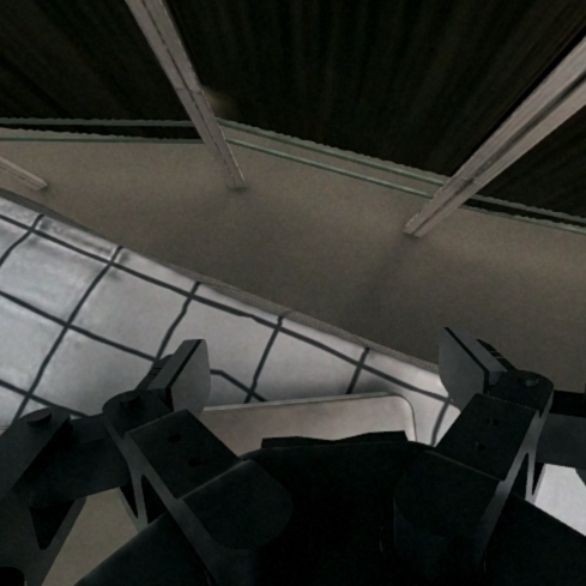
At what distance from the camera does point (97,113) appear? 65.4 centimeters
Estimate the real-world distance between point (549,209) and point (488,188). 11.8 centimeters
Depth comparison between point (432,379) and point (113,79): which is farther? Point (113,79)
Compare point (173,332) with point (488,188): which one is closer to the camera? Point (173,332)
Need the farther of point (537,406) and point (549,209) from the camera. Point (549,209)
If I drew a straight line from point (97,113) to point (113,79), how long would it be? 11.5 centimeters
